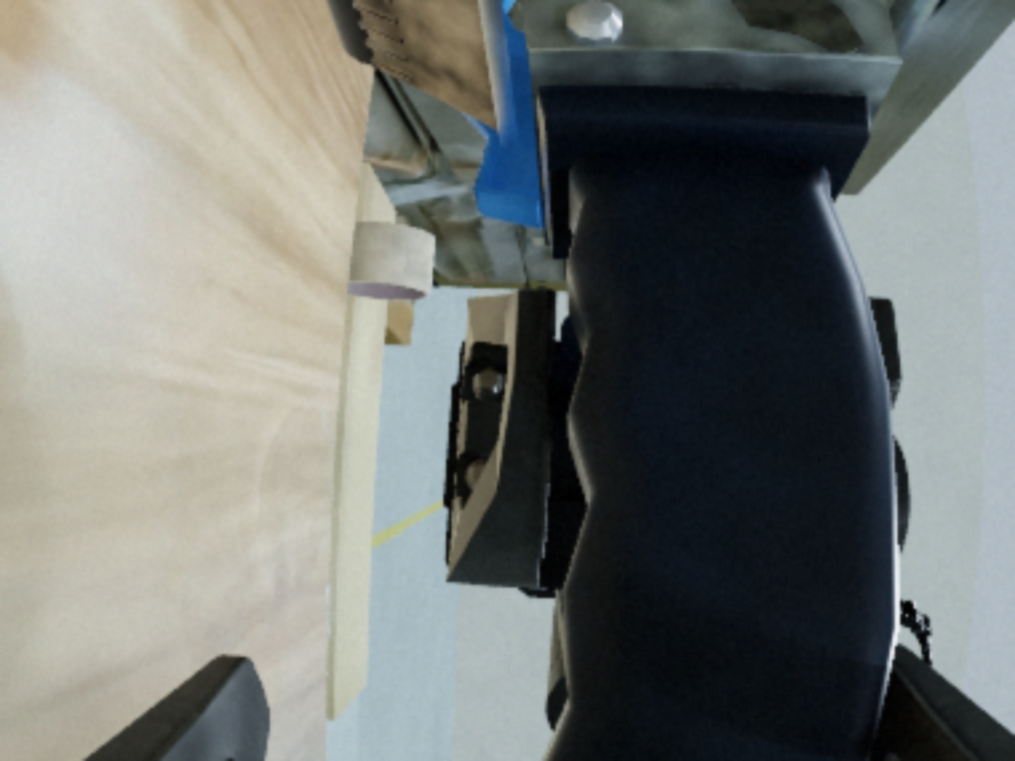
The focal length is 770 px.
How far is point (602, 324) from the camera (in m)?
0.101
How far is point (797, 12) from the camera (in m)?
0.102
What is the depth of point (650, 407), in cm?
9.4
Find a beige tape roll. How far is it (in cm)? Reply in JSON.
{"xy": [375, 260], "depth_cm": 58.2}
